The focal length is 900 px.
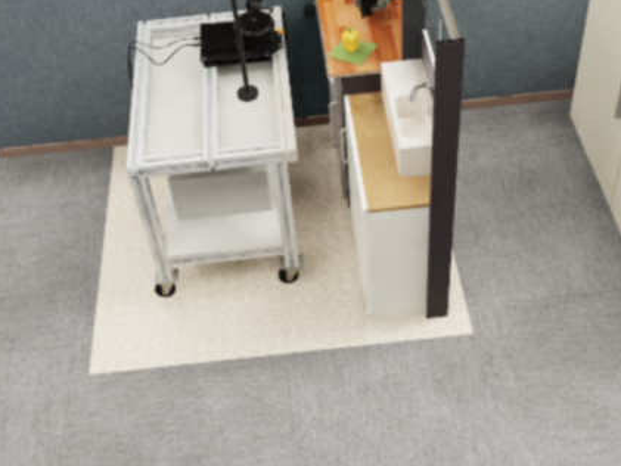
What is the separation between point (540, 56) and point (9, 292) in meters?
1.873

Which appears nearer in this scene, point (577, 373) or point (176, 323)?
point (577, 373)

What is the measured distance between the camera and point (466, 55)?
118.09 inches

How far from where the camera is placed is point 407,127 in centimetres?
239.4

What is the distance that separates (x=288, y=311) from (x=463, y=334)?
502mm

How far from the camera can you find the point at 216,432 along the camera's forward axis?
234.7cm

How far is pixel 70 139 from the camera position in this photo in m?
3.130

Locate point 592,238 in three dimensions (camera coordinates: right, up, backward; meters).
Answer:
(0.847, -0.016, -2.711)

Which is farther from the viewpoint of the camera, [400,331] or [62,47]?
[62,47]

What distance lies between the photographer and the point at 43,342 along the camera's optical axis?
8.496ft

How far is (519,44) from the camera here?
9.795 ft

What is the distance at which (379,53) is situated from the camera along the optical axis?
253.3 cm

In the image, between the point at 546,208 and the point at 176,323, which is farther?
the point at 546,208

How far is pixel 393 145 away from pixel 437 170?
27.1 centimetres

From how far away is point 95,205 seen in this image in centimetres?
296.3

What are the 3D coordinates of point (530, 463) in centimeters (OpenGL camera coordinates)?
(54.2, -56.9, -222.2)

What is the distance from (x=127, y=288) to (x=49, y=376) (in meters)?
0.354
